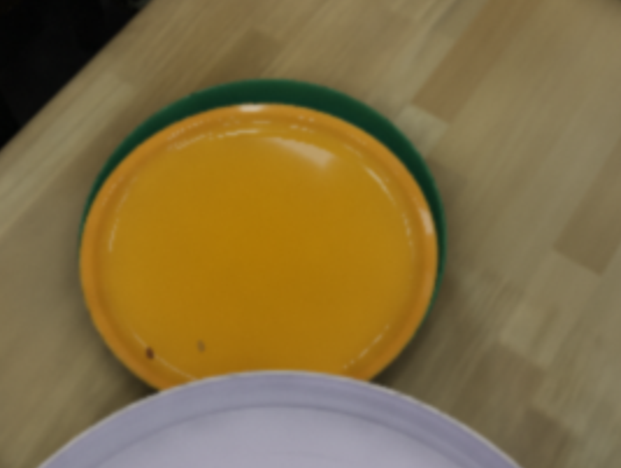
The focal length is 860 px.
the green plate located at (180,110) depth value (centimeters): 47
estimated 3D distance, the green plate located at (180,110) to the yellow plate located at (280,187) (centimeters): 7
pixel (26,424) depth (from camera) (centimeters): 41
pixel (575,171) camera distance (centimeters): 47
